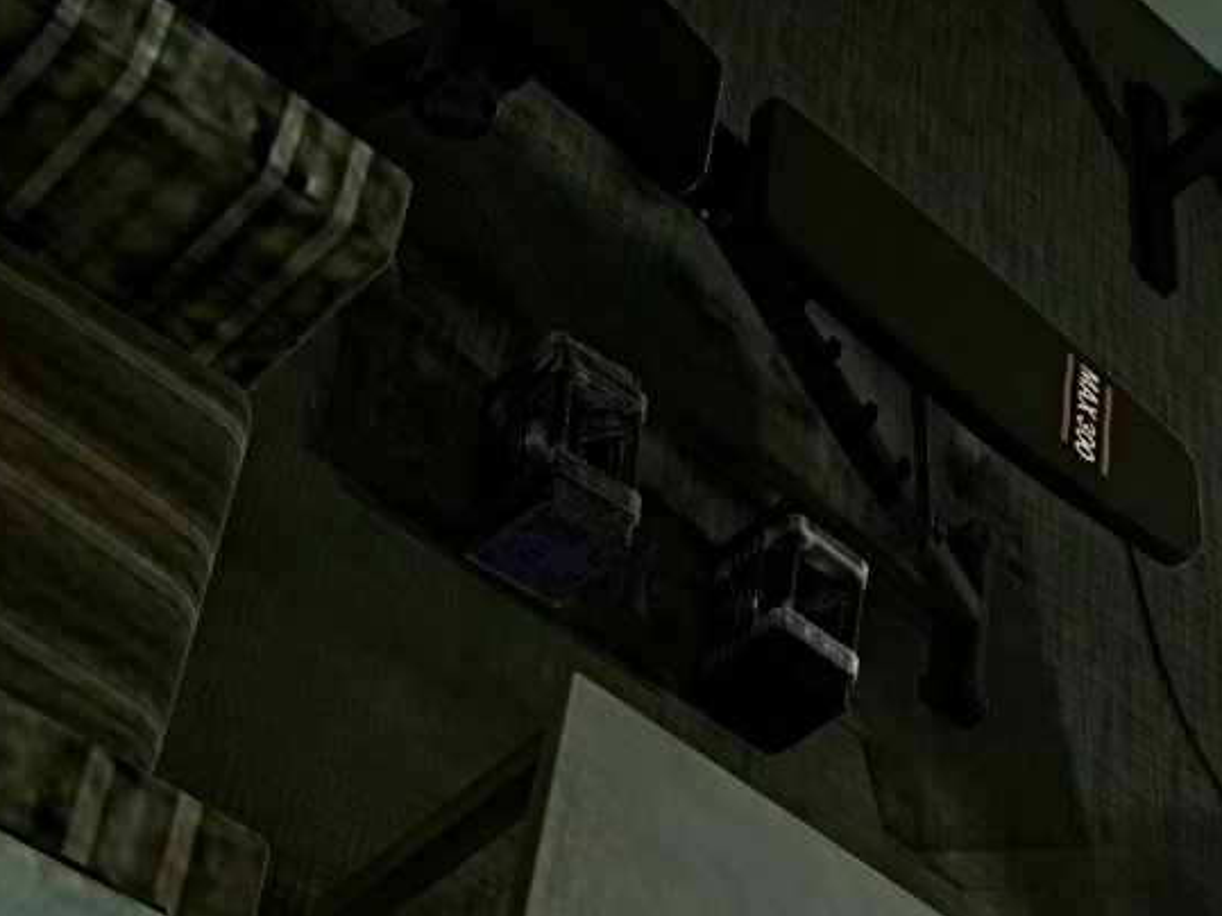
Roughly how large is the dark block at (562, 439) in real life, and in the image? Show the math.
Physical size ≈ 32.8 cm
Opposite edges: (545, 600), (574, 337)
Size in the image = √((574 - 545)² + (600 - 337)²) = 265 px
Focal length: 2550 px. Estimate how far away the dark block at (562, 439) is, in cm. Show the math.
Depth = focal length × physical size / size in the image = 2550 × 32.8 / 265 = 315.6 cm
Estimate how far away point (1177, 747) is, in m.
4.018
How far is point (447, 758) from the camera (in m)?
2.851
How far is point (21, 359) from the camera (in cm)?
208.2
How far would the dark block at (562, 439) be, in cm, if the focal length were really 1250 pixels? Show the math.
Depth = focal length × physical size / size in the image = 1250 × 32.8 / 265 = 154.7 cm
